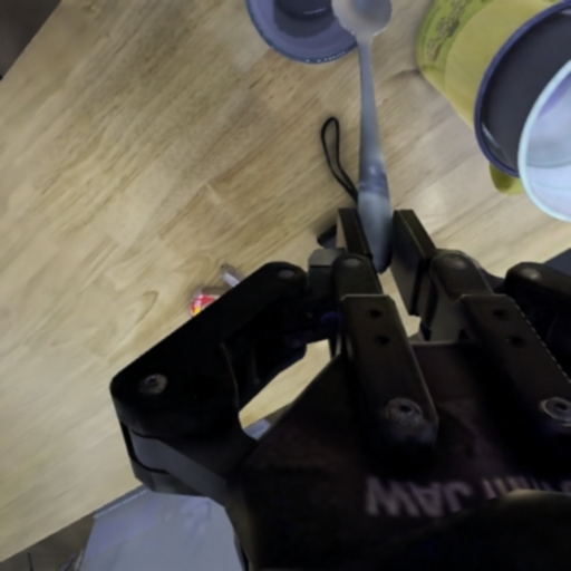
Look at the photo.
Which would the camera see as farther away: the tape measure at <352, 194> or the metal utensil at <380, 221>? the tape measure
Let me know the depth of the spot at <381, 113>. around 435 mm
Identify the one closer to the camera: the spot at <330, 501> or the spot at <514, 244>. the spot at <330, 501>
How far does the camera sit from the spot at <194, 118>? around 437 mm
